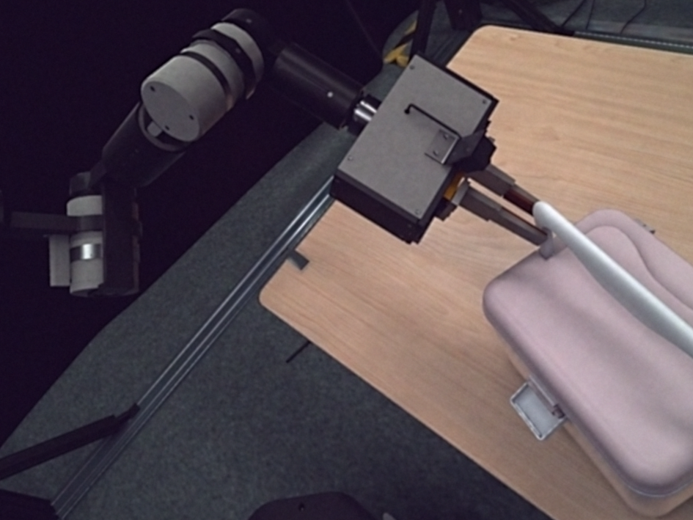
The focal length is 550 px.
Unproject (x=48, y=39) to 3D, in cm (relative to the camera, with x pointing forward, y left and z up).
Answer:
(145.6, 78.0, 57.7)

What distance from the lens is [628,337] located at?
0.430m

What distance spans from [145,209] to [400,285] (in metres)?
1.291

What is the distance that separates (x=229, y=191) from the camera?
1922 mm

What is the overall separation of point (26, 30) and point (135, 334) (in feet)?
3.041

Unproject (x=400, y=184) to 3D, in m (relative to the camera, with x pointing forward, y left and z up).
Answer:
(0.440, -0.043, 0.060)

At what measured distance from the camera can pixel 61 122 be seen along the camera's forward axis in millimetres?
1542

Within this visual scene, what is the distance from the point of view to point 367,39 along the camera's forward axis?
195.1 cm

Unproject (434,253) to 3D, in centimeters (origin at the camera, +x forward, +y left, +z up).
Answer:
(73.4, -11.7, 0.9)

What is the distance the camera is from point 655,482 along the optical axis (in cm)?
37.7

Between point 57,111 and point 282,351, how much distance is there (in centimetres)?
90.6

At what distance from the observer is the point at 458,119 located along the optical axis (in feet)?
1.522

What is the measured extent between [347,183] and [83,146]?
1.414 m

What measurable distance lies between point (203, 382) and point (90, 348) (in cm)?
53.1

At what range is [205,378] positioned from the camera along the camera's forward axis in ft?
5.228

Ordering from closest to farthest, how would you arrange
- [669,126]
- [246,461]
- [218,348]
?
1. [669,126]
2. [246,461]
3. [218,348]

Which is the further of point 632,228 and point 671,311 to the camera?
point 632,228

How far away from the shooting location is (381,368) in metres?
0.677

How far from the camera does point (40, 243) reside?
5.438 ft

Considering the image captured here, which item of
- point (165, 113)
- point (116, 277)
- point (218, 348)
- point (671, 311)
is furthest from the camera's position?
point (218, 348)

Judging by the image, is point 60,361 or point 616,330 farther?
point 60,361

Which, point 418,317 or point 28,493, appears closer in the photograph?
point 418,317

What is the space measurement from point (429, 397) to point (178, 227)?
1.433 metres
